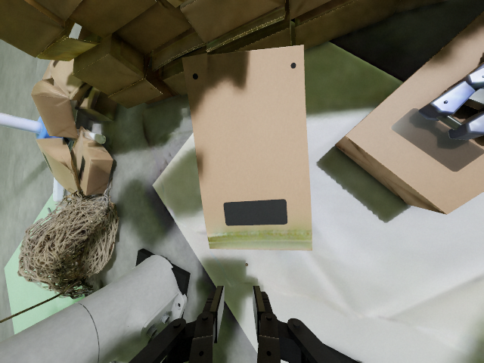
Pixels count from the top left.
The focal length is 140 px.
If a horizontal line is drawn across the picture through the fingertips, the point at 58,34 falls above it.
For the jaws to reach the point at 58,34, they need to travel 0.269m left, 0.343m up and 0.025m forward.
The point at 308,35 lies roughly 0.392m from the fingertips.
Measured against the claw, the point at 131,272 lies left.
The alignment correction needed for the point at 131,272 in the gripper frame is 0.240m left and 0.061m down.
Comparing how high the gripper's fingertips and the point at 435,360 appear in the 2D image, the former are higher.
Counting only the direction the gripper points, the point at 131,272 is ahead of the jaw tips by 0.179m.
